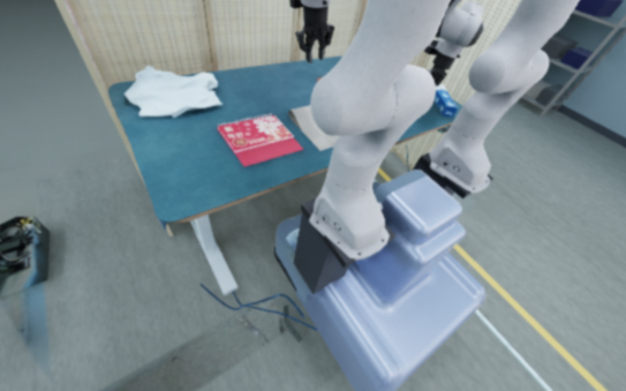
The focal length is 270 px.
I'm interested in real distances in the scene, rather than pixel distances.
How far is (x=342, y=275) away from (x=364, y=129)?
665mm

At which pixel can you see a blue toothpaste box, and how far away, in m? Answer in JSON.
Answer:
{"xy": [445, 111], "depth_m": 1.200}

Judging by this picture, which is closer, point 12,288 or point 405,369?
point 405,369

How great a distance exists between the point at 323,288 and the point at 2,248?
1327 mm

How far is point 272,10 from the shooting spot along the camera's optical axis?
141.2 centimetres

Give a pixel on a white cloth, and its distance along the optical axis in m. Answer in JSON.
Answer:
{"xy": [157, 85], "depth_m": 0.983}

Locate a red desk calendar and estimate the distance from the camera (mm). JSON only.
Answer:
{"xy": [259, 133], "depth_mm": 927}

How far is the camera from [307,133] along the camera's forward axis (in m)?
0.97

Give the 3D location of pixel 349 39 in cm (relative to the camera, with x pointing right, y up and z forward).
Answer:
(25.8, 107.5, 186.7)

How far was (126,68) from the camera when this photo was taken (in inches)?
49.72

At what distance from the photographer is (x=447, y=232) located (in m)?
0.82

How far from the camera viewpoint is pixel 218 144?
0.88 metres

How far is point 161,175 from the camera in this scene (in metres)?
0.76

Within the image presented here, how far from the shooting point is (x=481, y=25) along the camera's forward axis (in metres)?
0.91

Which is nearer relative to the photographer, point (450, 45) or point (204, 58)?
point (450, 45)

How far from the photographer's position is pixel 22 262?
1179mm

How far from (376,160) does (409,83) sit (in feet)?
0.51

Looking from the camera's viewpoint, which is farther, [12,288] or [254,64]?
[254,64]

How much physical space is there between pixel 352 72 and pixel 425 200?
51.9 cm

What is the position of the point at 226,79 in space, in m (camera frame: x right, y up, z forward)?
(-0.362, 0.489, 1.154)
